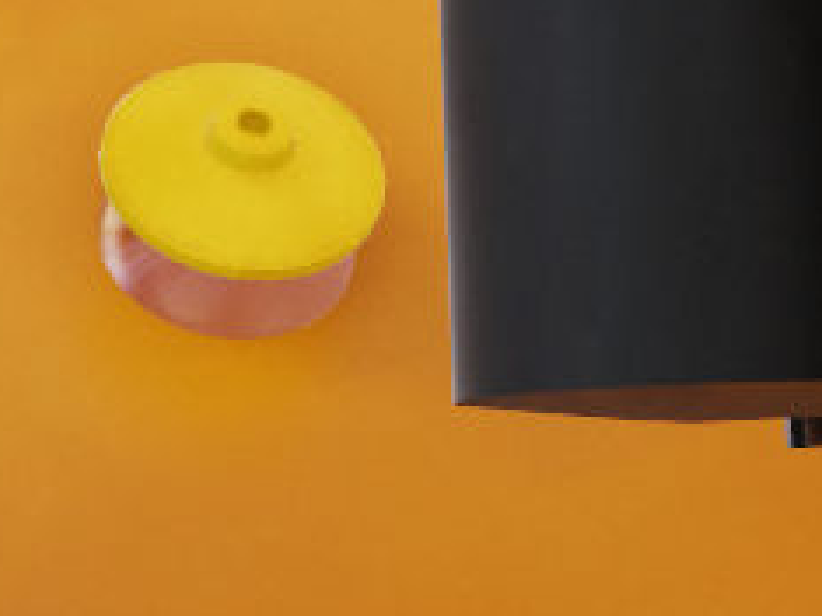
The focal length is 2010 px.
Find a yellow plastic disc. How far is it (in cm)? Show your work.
Position in the image: (239, 166)
Edge pixels: (101, 201), (380, 201)
Apparent size = 380 - 101 = 279 px
Real size ≈ 2.3 cm
Distance = focal length * real size / apparent size = 2010 * 2.3 / 279 = 16.6 cm
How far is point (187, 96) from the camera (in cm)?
17.4
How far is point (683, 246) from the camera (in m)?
0.042
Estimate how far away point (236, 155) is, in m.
0.167
